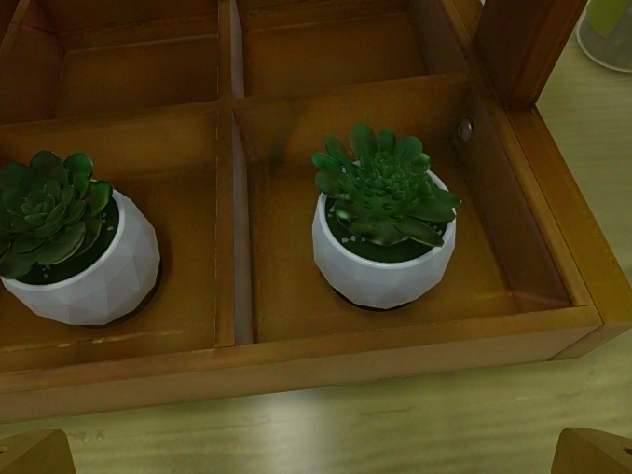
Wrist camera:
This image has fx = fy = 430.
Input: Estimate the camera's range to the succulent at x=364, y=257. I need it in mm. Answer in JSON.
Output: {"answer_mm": 161}
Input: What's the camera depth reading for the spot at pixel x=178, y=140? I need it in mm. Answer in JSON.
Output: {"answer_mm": 224}
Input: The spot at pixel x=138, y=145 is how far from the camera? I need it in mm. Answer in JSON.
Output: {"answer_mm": 224}
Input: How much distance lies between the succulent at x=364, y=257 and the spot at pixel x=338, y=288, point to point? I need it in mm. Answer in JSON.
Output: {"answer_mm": 24}
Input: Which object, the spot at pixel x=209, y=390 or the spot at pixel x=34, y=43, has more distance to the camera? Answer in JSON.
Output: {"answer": "spot at pixel x=34, y=43"}
